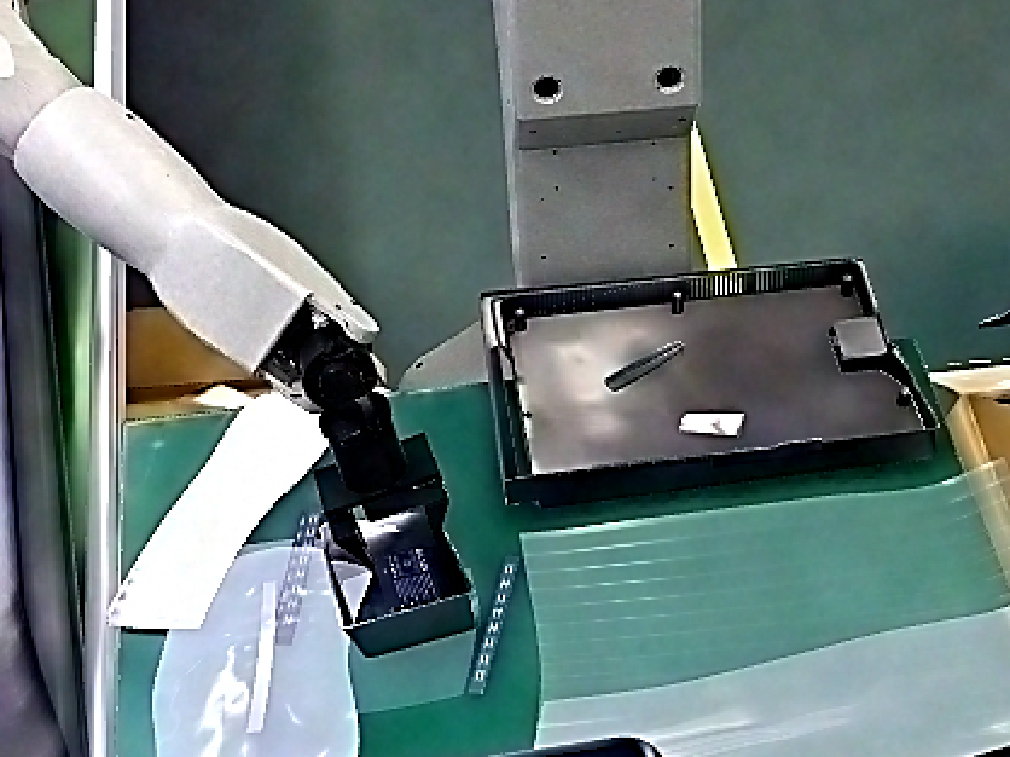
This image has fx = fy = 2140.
| the black housing located at (827, 397) - width | 0.42 m |
